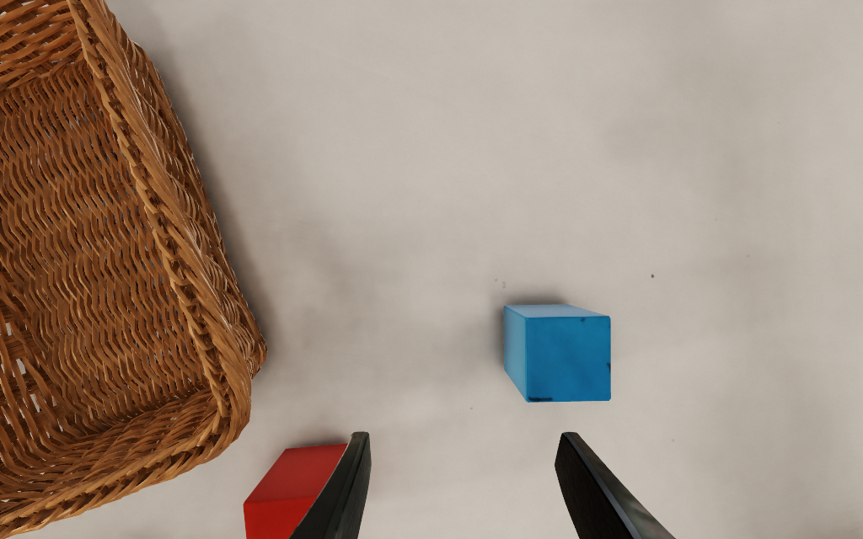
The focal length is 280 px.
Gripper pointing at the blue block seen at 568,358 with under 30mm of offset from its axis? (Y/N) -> N
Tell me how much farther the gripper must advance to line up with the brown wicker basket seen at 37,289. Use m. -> 0.093m
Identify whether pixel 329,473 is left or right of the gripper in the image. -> left
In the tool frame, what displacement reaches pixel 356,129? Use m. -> left: 0.070m, up: 0.131m, forward: 0.152m
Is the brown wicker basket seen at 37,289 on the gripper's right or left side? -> left
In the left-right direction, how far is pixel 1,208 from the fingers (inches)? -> left: 12.2in
